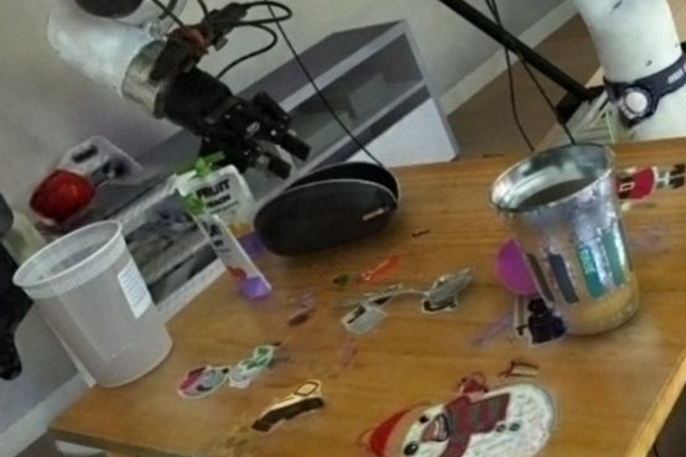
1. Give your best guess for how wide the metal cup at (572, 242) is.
Around 3.1 in
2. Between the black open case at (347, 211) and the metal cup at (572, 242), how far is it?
Around 14.8 in
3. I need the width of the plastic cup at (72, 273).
Around 3.7 in
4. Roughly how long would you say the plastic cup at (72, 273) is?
Around 6.7 in
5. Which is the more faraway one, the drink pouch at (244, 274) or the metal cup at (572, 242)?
The drink pouch
